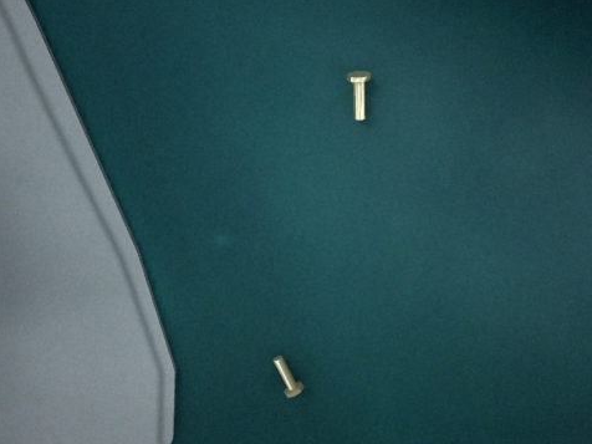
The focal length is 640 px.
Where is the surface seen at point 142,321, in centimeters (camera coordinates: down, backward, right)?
(2.1, -13.7, -3.3)

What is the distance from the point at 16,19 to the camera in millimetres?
115

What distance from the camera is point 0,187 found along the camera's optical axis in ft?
0.41

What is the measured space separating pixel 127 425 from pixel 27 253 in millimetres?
46

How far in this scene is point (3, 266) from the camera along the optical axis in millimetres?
132

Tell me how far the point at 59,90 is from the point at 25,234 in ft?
0.10

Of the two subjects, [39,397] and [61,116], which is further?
[39,397]

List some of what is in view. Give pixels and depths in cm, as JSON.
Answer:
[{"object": "small metal fastener", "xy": [285, 373], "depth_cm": 14.1}]

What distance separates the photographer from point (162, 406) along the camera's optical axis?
0.476 feet

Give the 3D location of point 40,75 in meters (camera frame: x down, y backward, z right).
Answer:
(-0.027, -0.118, -0.047)

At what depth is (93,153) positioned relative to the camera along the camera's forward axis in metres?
0.12

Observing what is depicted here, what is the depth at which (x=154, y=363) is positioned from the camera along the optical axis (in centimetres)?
14.1

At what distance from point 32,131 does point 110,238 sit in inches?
1.00

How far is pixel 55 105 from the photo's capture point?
120 mm

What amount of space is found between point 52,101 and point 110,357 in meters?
0.06

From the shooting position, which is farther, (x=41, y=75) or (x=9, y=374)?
(x=9, y=374)

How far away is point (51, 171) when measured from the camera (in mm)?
125
